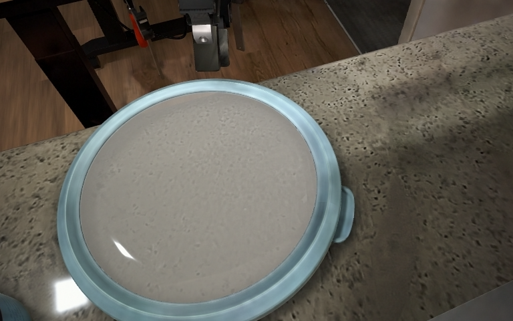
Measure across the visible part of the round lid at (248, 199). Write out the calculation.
Physical size ≈ 22.5 cm
Edges: (58, 199), (353, 199)
Size in pixels = 353 - 58 = 295 px
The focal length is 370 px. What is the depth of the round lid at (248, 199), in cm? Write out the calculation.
Distance from the camera = focal length * physical size / size in pixels = 370 * 22.5 / 295 = 28.2 cm
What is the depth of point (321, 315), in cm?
23.9
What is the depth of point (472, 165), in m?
0.29
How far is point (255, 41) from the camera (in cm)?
169.0
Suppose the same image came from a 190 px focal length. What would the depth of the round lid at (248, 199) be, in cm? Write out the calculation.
Distance from the camera = focal length * physical size / size in pixels = 190 * 22.5 / 295 = 14.5 cm
